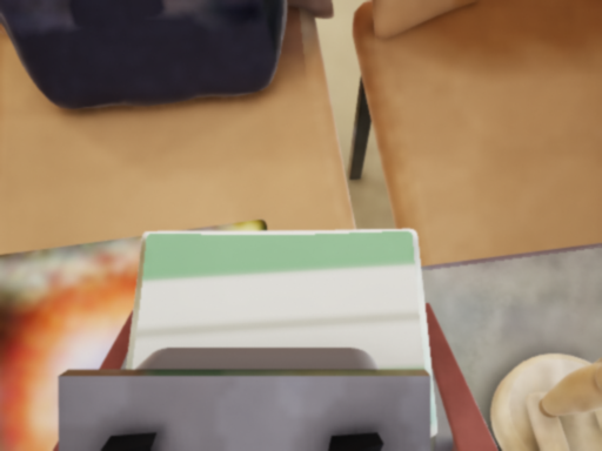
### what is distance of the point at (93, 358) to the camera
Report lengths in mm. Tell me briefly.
I'd say 306mm.

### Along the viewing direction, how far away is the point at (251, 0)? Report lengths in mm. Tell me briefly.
Around 662mm.

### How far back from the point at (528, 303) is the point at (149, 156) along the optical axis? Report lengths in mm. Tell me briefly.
The point at (149, 156) sits 389mm further back.

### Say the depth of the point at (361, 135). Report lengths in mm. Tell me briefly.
That's 1105mm.

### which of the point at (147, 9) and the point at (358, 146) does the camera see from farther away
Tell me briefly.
The more distant is the point at (358, 146).

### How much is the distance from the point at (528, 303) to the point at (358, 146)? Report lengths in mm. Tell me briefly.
roughly 791mm

